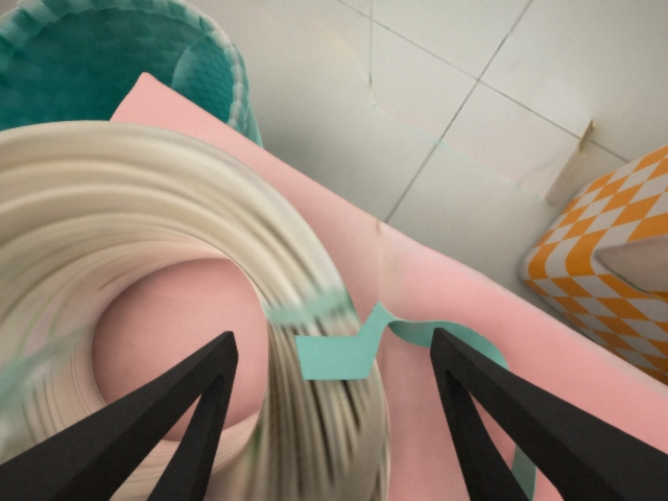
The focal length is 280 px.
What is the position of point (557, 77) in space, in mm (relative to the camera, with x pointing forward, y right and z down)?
(507, 401, -309)

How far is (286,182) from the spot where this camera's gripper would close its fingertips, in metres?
0.097

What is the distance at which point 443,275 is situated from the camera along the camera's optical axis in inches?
6.12

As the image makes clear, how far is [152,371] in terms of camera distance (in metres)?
0.148

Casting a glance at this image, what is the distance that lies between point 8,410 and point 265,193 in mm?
124

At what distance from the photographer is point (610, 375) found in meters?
0.148

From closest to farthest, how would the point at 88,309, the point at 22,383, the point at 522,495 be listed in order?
the point at 522,495, the point at 22,383, the point at 88,309

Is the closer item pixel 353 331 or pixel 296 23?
pixel 353 331

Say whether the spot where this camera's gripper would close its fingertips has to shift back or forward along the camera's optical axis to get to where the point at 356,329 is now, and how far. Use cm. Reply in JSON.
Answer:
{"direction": "back", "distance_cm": 1.7}

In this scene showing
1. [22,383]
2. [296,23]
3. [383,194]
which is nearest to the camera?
[22,383]

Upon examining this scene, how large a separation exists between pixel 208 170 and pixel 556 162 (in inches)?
23.10

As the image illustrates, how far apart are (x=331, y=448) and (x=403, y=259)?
0.101 meters

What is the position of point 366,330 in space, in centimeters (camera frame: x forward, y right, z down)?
(9.3, 1.1, 2.6)

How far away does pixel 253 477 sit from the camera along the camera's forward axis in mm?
84

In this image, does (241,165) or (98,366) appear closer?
(241,165)

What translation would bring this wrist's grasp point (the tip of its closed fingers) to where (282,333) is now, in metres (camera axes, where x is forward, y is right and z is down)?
(-0.015, -0.017, -0.007)

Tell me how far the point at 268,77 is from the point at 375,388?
0.563 metres

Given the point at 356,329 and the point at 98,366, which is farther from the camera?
the point at 98,366

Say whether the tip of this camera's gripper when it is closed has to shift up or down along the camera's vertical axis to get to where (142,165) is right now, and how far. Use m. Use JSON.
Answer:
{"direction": "up", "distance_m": 0.062}

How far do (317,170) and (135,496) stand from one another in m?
0.447

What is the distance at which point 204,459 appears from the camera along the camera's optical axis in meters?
0.083

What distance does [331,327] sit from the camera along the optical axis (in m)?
0.088

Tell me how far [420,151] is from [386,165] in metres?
0.063

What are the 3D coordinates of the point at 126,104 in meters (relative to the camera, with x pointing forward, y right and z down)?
(0.171, -0.125, -0.088)

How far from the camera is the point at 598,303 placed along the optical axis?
1.145ft

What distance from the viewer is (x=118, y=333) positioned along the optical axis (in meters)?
0.151

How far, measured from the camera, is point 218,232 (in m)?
0.093
